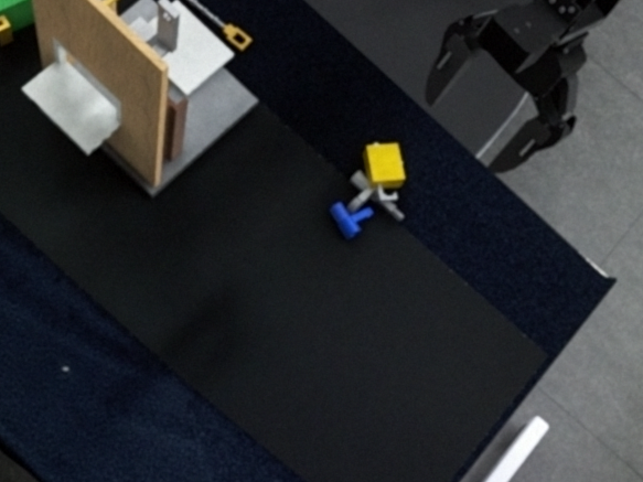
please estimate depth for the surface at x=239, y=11 1.32 meters.
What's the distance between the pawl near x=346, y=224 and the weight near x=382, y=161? 0.08 meters.
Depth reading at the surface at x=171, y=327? 1.19 meters.
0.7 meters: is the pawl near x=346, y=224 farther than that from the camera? Yes.
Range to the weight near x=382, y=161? 1.25 meters.
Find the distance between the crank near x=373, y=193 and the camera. 1.26 meters.
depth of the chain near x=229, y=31 1.30 meters.
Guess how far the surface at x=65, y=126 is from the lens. 1.14 meters.
